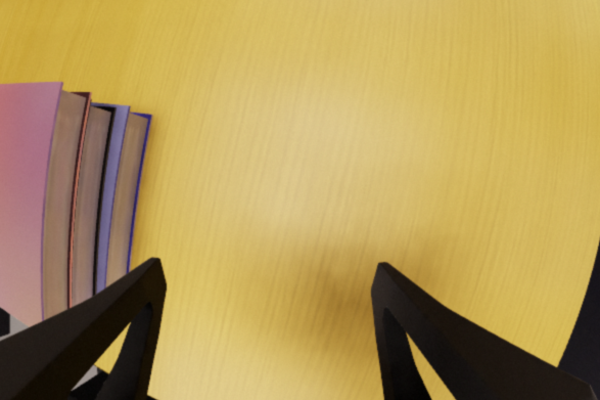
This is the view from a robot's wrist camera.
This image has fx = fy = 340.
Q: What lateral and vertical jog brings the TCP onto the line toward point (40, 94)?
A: Jog 14.4 cm to the left and 4.0 cm up.
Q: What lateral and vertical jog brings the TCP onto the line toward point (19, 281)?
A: Jog 16.3 cm to the left and 6.6 cm down.
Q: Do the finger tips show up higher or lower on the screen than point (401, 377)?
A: The finger tips are higher in the photo.
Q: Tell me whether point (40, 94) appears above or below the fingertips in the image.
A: Point (40, 94) appears above the fingertips in the image.
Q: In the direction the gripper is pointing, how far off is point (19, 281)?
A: Around 3.8 cm forward.
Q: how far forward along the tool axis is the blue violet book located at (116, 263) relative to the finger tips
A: 9.8 cm or so.
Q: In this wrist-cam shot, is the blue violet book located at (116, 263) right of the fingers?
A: no
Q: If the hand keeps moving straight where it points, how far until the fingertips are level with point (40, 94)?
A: 9.5 cm.
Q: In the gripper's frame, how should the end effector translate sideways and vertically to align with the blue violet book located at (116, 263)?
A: The alignment correction needed for the blue violet book located at (116, 263) in the end effector's frame is 12.1 cm to the left and 9.6 cm down.
